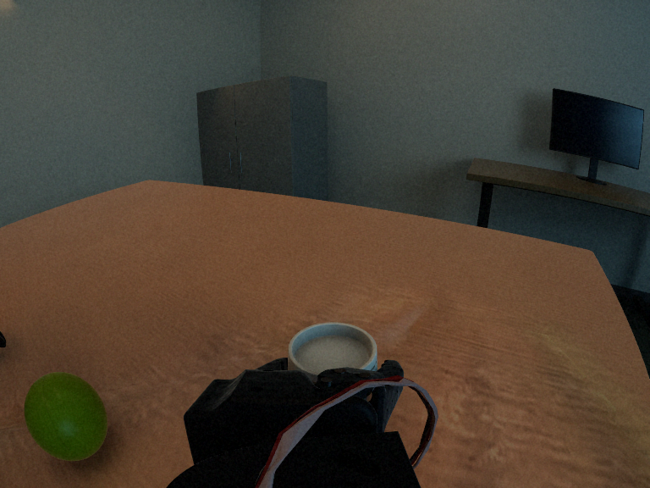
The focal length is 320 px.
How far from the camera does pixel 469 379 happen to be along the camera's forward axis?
0.725 ft

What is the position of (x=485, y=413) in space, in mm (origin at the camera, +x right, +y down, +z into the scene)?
(117, 124, 187)

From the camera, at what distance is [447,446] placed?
0.167 metres

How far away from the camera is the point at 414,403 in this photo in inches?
8.08

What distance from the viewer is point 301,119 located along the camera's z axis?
1.822 m

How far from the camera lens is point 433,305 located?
0.325 meters

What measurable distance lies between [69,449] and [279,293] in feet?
0.881

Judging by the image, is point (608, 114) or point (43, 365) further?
point (608, 114)

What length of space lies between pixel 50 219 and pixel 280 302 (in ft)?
2.886

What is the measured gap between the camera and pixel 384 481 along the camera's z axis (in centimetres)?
5.9

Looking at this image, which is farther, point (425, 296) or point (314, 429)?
point (425, 296)

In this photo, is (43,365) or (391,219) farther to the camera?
(391,219)

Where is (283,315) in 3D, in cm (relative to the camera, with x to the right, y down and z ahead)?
(-4.3, 7.3, 31.5)

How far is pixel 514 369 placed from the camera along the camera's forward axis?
0.223m

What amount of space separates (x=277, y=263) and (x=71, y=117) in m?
1.797

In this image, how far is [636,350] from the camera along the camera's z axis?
0.205 m

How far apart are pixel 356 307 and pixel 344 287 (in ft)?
0.146

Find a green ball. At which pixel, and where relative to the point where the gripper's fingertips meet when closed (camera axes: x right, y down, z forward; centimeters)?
(80, 415), offset (-13.9, 3.0, -5.6)
